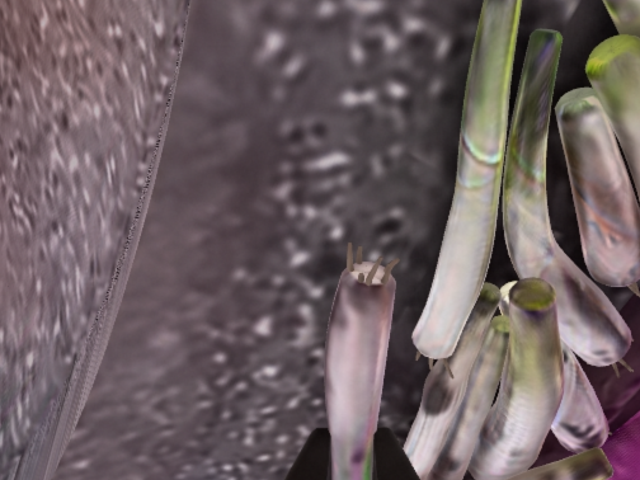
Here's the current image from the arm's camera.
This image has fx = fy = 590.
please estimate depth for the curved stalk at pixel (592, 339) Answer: about 11.5cm
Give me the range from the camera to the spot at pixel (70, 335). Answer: about 17.5cm
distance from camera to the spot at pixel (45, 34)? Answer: about 18.1cm
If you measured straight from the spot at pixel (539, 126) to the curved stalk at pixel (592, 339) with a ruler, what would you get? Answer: about 4.8cm
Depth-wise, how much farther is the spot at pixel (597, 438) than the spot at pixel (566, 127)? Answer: about 3.9cm
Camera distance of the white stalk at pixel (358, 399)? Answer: about 9.2cm
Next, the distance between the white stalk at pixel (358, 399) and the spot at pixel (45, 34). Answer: about 15.1cm
